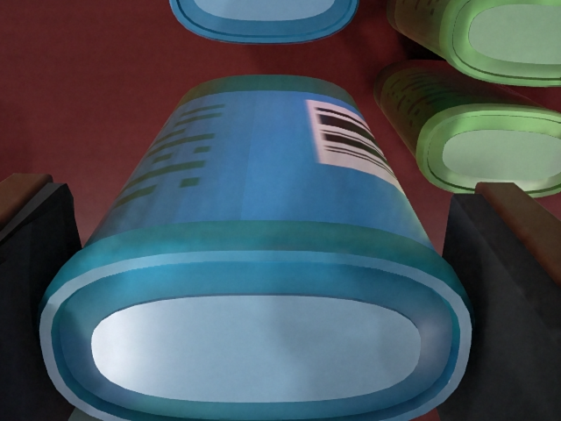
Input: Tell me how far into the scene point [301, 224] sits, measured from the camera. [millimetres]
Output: About 51 millimeters.
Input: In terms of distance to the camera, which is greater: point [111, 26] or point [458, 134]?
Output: Point [111, 26].
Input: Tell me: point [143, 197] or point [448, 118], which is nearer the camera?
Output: Point [143, 197].
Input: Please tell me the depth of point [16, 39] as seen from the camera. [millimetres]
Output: About 197 millimeters.
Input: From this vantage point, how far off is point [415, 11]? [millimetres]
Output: About 152 millimeters.
